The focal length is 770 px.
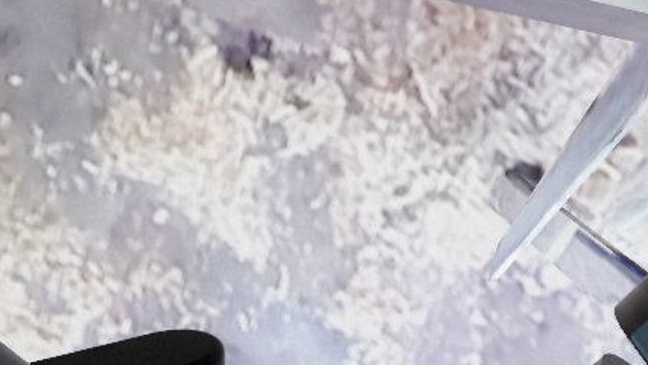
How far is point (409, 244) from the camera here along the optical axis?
93.5 cm

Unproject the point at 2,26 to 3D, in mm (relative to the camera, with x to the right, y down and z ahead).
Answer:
(-340, -169, 904)

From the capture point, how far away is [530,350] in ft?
3.139

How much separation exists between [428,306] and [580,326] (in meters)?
0.201

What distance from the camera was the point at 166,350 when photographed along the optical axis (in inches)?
4.52

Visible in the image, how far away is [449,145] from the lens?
2.978 feet

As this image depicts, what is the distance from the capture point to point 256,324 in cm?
96.3

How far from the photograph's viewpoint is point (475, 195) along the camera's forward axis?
919 millimetres

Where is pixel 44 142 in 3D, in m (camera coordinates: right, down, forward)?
(-0.305, -0.045, 0.928)

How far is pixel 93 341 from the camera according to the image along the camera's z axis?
97.5 cm

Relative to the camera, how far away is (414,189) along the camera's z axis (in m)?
0.921

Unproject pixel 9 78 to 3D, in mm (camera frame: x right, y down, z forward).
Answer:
(-337, -114, 915)

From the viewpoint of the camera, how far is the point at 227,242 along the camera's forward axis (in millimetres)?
943
